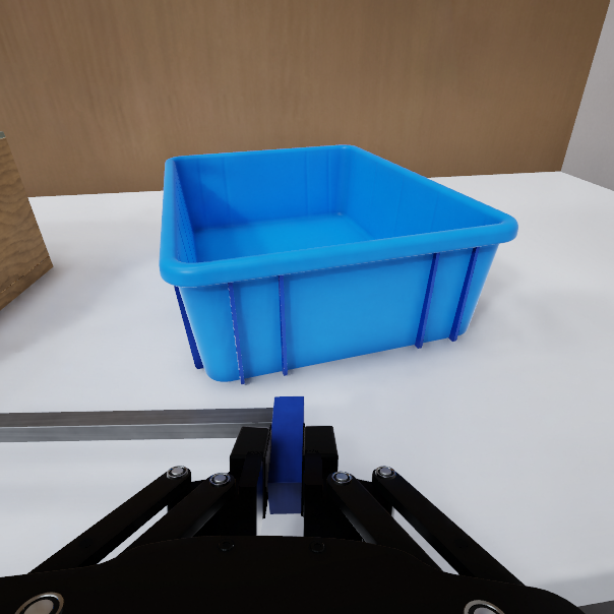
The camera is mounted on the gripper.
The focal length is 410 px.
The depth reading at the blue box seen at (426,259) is 19.7 cm.
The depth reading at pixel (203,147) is 50.5 cm.
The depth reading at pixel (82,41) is 43.5 cm.
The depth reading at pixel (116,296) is 28.7 cm.
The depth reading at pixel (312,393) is 20.0 cm.
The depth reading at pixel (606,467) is 16.2 cm.
